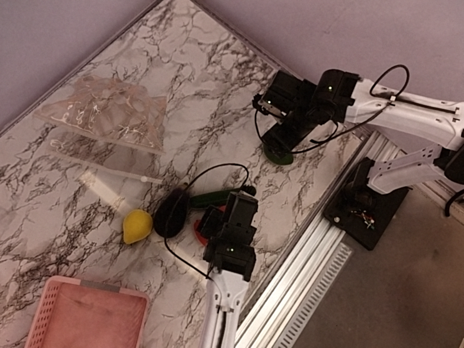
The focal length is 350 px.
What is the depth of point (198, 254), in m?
0.85
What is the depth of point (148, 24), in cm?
99.2
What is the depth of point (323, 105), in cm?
58.5
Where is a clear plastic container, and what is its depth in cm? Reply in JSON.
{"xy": [88, 111], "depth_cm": 71.0}
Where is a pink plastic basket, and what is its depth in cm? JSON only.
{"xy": [93, 318], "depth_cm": 77.0}
